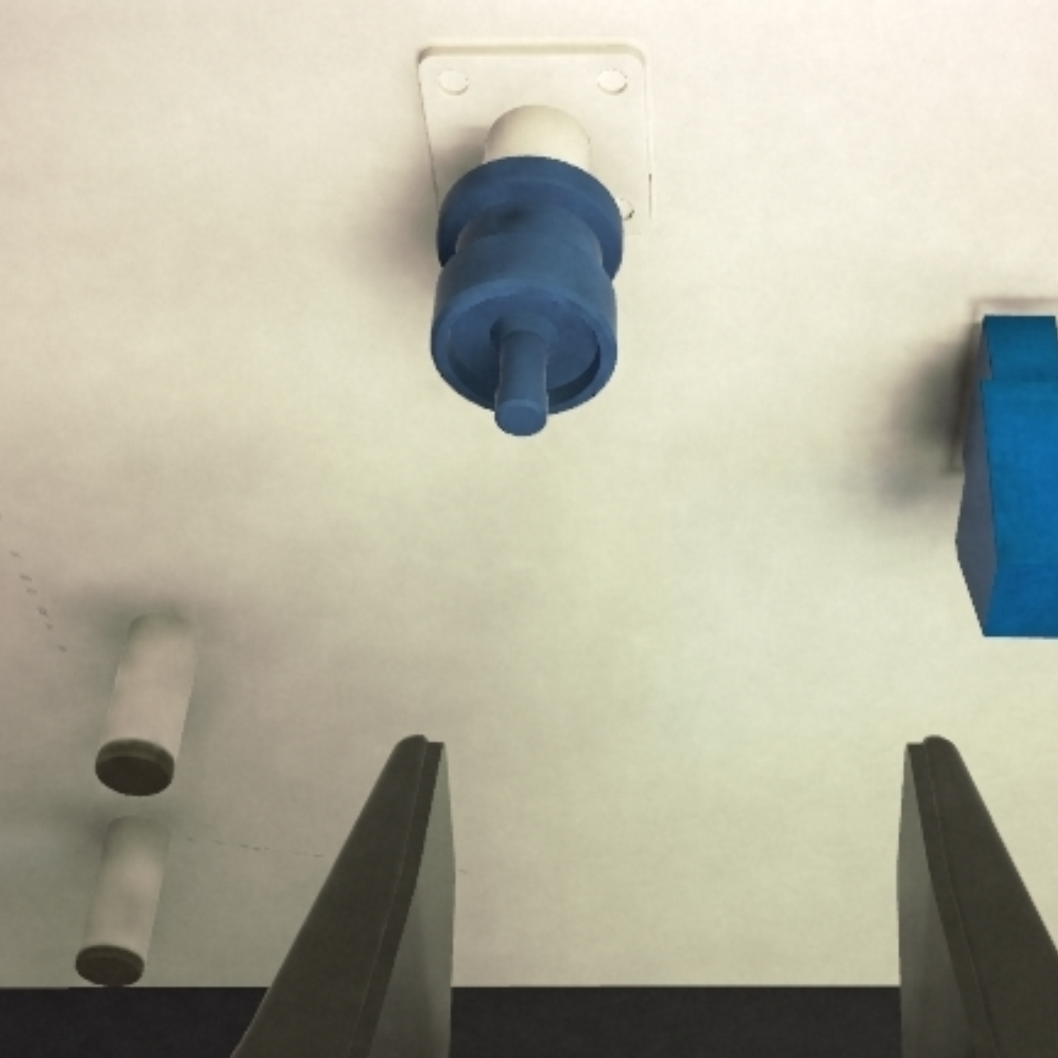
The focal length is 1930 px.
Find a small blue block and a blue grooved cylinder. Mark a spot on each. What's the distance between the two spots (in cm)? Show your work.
Small blue block: at (1024, 434), depth ≈ 15.9 cm
Blue grooved cylinder: at (505, 285), depth ≈ 13.3 cm
Gap across the image ≈ 4.1 cm
Depth gap = 15.9 - 13.3 = 2.6 cm
Distance = sqrt(gap across the image^2 + depth gap^2) = sqrt(4.1^2 + 2.6^2) = 4.9 cm
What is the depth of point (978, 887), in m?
0.108
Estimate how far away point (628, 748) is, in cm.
21.8
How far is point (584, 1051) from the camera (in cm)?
28.8
